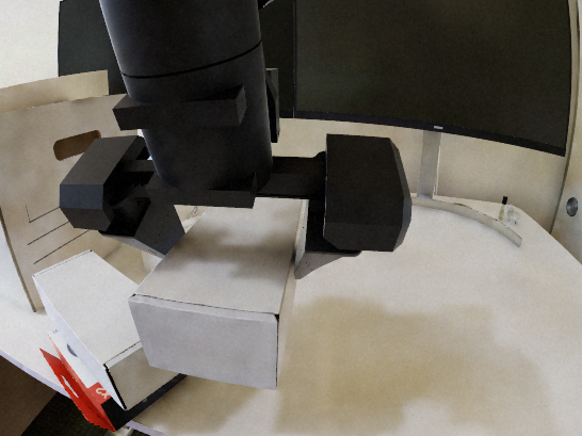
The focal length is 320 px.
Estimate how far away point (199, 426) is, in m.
0.230
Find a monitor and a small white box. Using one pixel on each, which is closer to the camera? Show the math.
Monitor: at (391, 38), depth ≈ 52.1 cm
Small white box: at (220, 315), depth ≈ 13.9 cm
Depths: 13.9 < 52.1
Answer: small white box
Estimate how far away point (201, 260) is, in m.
0.183
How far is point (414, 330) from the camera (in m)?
0.330
